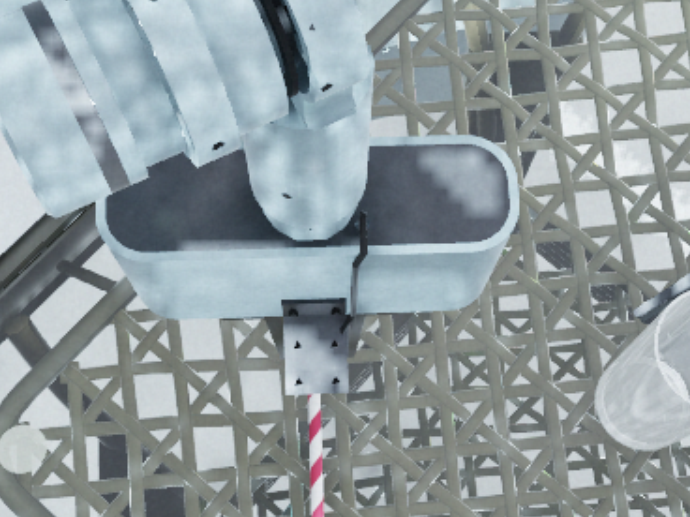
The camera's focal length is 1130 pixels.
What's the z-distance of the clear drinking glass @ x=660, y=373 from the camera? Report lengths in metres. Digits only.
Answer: 0.485
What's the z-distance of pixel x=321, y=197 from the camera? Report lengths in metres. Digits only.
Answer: 0.377
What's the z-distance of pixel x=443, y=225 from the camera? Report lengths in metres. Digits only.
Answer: 0.425
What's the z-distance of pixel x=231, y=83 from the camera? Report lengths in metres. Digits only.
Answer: 0.280
